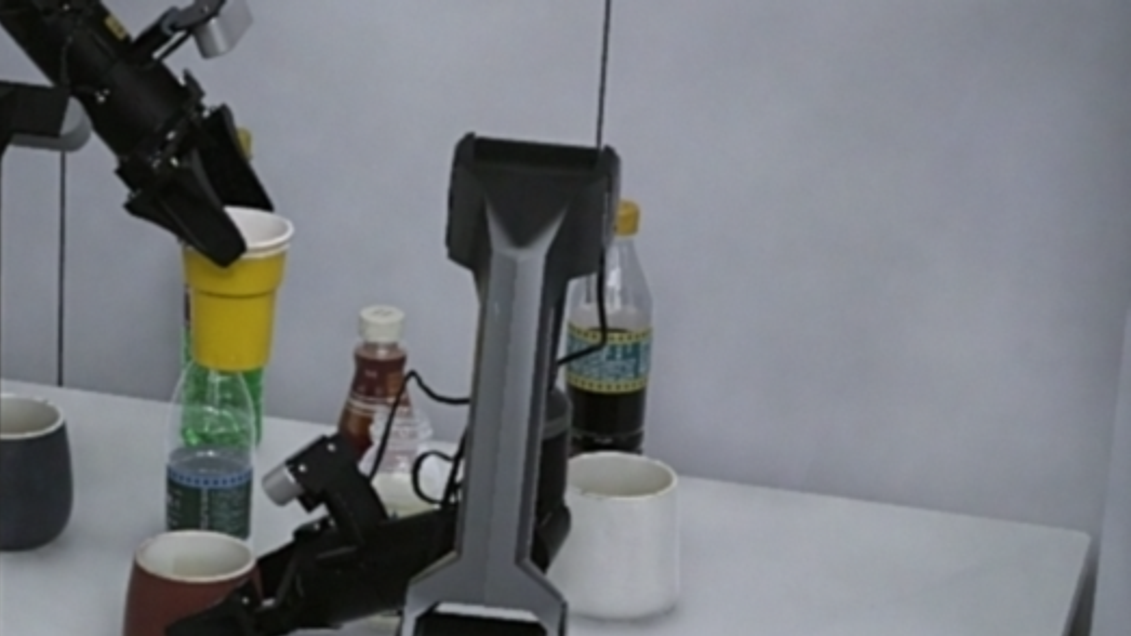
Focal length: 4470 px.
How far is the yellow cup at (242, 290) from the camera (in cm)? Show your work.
Actual size ≈ 5.9 cm
Endpoints: (183, 280), (276, 297)
Size in the image = sqrt((276 - 183)^2 + (297 - 280)^2) = 95 px
Distance from the camera = focal length * actual size / size in the image = 4470 * 5.9 / 95 = 277.6 cm
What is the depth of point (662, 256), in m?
3.202
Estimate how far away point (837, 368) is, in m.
3.200
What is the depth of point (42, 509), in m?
3.057
